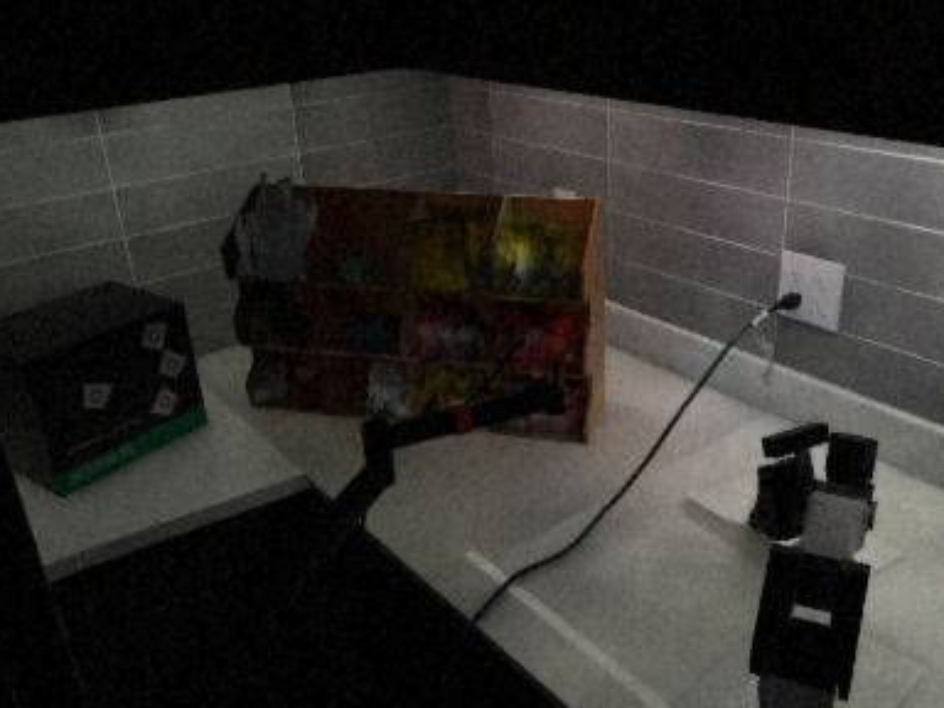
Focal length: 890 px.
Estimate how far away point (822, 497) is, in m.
1.002
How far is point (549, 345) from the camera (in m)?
1.597
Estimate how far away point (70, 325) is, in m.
1.533
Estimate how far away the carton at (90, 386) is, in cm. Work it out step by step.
True span: about 33.8 cm
Endpoints: (60, 297), (118, 469)
Span in pixels = sqrt((118 - 60)^2 + (469 - 297)^2) = 182 px
Depth = focal length * true span / span in pixels = 890 * 33.8 / 182 = 165.3 cm
